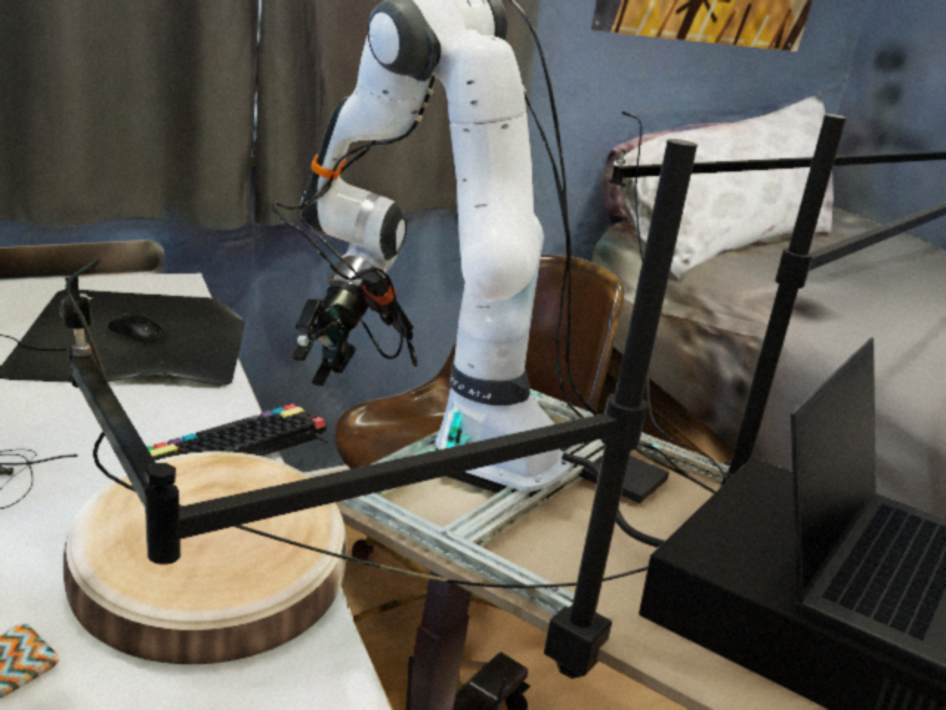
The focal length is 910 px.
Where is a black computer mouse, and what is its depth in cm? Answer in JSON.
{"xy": [147, 329], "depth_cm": 179.5}
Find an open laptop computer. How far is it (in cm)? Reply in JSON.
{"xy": [840, 543], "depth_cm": 116.6}
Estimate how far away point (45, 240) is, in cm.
208.3
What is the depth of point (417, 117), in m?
1.43
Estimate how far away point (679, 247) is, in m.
2.56
